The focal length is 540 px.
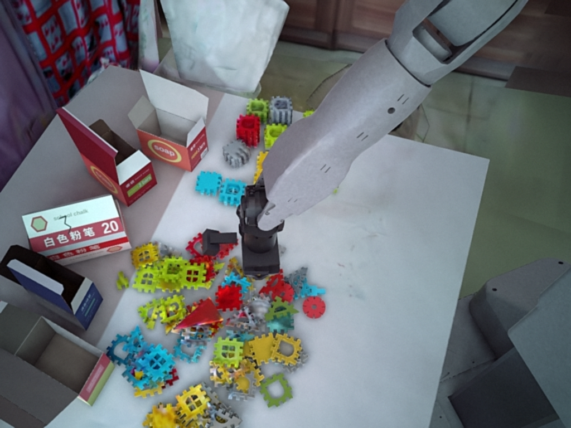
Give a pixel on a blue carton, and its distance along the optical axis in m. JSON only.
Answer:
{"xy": [79, 290], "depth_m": 0.923}

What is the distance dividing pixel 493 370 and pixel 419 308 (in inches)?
6.68

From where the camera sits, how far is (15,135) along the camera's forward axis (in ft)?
3.84

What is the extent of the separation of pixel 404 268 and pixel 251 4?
68.3 centimetres

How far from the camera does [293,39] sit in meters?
1.99

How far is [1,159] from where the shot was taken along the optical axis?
46.53 inches

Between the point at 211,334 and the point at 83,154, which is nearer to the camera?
the point at 211,334

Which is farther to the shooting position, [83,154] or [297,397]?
[83,154]

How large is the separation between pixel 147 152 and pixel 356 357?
62.6 centimetres

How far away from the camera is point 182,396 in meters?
0.92

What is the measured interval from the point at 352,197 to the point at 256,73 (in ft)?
1.29

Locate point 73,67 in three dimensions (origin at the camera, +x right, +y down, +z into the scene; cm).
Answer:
(-48.3, -33.5, 123.9)

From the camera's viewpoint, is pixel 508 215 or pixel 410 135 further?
pixel 508 215

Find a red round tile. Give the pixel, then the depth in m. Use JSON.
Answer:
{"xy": [317, 302], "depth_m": 1.047}

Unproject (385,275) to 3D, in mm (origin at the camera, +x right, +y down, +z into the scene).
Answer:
(200, 122, 1090)

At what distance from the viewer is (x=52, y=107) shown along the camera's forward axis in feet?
4.25

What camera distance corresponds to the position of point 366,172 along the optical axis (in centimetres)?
121.9

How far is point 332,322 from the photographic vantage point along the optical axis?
1034 mm

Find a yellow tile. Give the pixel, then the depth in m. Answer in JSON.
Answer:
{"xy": [164, 420], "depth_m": 0.908}

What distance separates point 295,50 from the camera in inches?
80.06
